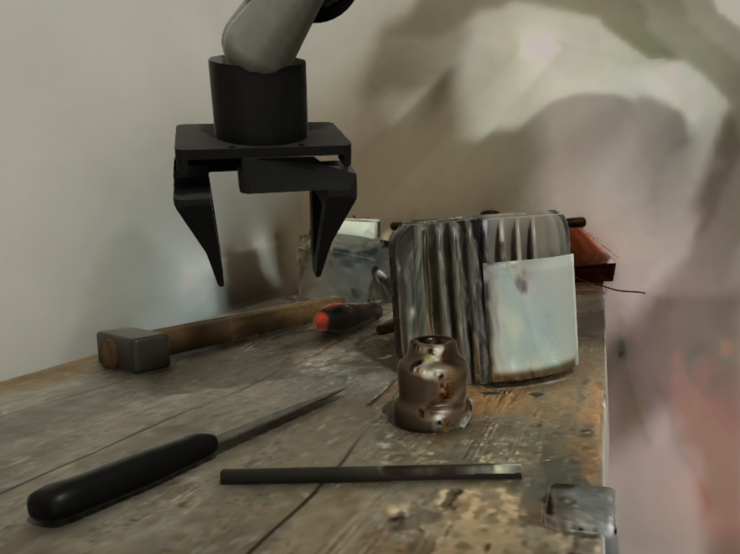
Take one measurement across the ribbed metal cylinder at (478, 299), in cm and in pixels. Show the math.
Actual size ≈ 14.4 cm
Opposite edges: (392, 306), (575, 293)
Size in the image = √((575 − 392)² + (306 − 293)²) = 183 px
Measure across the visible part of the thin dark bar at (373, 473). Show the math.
Actual size ≈ 14.0 cm
Opposite edges: (220, 476), (521, 471)
Size in the image = √((521 − 220)² + (476 − 471)²) = 301 px
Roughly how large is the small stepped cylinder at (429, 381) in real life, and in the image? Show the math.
Actual size ≈ 6.1 cm
Opposite edges: (426, 335), (434, 433)
Size in the image = √((434 − 426)² + (433 − 335)²) = 98 px
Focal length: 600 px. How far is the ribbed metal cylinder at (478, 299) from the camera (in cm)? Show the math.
Distance from the camera = focal length × actual size ÷ size in the image = 600 × 14.4 ÷ 183 = 47.2 cm
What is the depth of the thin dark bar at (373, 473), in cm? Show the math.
Distance from the camera = focal length × actual size ÷ size in the image = 600 × 14.0 ÷ 301 = 27.9 cm
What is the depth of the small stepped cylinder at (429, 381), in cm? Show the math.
Distance from the camera = focal length × actual size ÷ size in the image = 600 × 6.1 ÷ 98 = 37.3 cm
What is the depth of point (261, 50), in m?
0.329
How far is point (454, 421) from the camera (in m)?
0.342
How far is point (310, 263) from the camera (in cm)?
88.3
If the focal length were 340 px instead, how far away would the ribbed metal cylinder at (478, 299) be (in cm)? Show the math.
Distance from the camera = focal length × actual size ÷ size in the image = 340 × 14.4 ÷ 183 = 26.8 cm
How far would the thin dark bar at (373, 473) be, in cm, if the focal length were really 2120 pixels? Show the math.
Distance from the camera = focal length × actual size ÷ size in the image = 2120 × 14.0 ÷ 301 = 98.6 cm
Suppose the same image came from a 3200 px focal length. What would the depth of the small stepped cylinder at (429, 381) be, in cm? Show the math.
Distance from the camera = focal length × actual size ÷ size in the image = 3200 × 6.1 ÷ 98 = 199.2 cm
